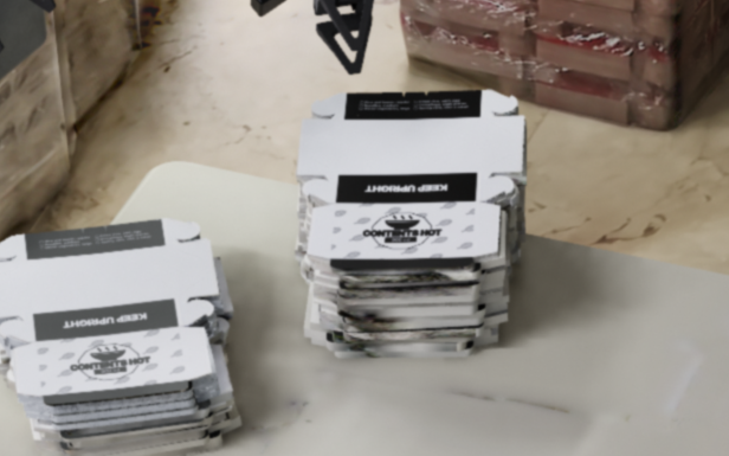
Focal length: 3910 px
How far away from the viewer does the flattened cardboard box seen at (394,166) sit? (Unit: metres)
4.54 m

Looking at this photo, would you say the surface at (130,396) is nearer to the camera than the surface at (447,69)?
Yep

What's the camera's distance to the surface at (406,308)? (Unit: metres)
4.43 m

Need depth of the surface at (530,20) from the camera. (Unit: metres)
6.08 m

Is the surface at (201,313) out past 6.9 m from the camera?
Nope

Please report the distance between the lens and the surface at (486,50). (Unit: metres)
6.14 m

